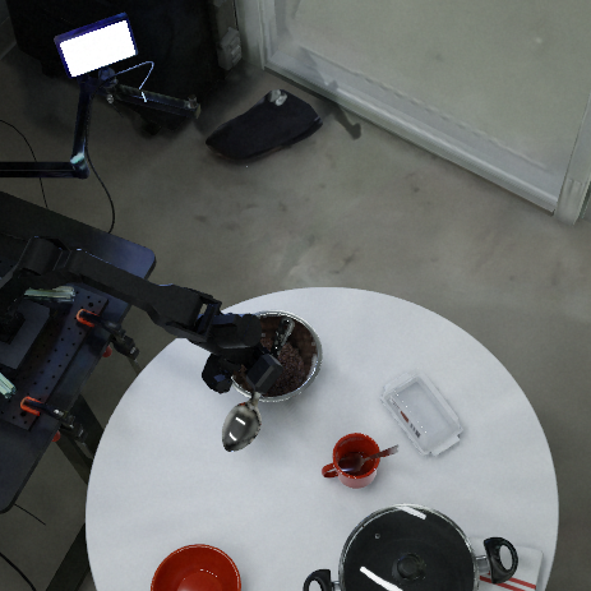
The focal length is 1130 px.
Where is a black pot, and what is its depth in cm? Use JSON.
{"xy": [494, 557], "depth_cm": 203.1}
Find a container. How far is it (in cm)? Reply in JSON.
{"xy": [414, 401], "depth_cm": 220.8}
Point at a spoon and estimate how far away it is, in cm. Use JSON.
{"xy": [246, 425], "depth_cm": 212.2}
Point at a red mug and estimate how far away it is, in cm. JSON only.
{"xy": [366, 478], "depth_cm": 216.1}
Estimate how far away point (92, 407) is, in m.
3.052
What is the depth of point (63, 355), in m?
2.204
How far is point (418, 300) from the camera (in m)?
3.225
